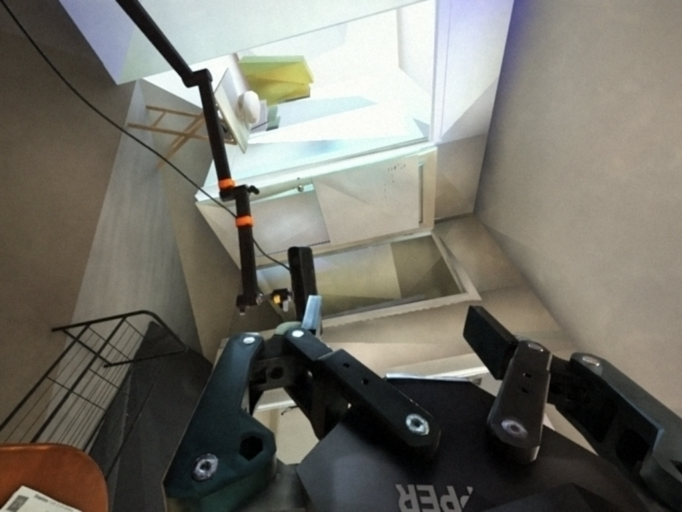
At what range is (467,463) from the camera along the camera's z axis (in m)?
0.066

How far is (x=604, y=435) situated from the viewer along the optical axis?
0.099 meters

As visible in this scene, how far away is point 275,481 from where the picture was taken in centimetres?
6.6

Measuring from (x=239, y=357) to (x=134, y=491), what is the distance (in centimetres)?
190.0

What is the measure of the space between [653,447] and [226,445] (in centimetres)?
11.3

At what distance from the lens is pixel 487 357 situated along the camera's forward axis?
0.441 ft

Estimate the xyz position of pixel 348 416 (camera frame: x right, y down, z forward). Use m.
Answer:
(0.002, 0.048, 0.079)

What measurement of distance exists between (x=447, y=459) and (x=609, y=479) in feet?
0.131

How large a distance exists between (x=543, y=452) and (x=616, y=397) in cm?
4.6

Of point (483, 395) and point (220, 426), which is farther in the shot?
point (483, 395)

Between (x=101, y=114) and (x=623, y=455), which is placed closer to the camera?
(x=623, y=455)

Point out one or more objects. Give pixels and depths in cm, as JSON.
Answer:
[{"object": "shoe rack", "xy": [3, 424], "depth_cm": 79.5}]

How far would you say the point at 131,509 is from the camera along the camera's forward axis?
126.9 cm

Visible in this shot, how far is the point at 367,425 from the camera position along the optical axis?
76 mm

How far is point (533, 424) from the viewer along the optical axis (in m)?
0.071

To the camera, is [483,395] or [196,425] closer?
[196,425]

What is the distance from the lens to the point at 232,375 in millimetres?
86

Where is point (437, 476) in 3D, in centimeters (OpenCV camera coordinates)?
(2.3, 5.2, 6.3)
